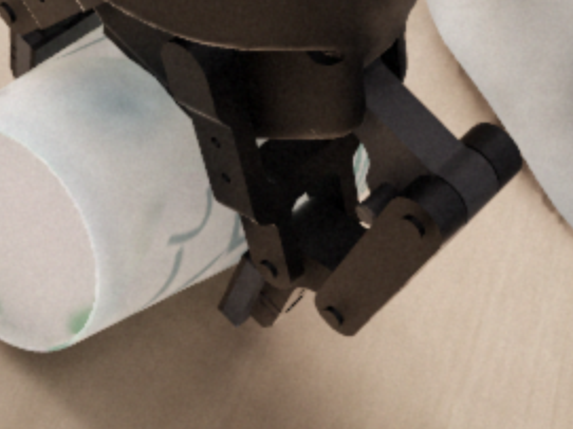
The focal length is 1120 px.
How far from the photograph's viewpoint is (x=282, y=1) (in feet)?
0.534

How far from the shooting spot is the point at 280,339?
11.75 inches

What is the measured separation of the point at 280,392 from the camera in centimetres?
28.5

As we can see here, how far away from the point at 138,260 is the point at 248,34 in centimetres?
7.7

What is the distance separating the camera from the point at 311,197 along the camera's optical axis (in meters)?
0.253

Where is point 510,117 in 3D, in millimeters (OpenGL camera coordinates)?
(87, 38, -433)

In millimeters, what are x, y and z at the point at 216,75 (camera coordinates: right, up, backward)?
(-12, 25, -201)

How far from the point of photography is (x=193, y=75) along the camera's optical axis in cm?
20.2

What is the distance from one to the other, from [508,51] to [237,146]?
0.240 metres

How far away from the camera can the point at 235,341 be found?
29.0cm

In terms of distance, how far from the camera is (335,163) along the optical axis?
238 mm

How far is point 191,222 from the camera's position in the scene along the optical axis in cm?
24.1

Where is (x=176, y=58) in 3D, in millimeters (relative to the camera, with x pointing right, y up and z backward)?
(-20, 28, -203)

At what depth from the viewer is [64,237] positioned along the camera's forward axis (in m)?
0.234
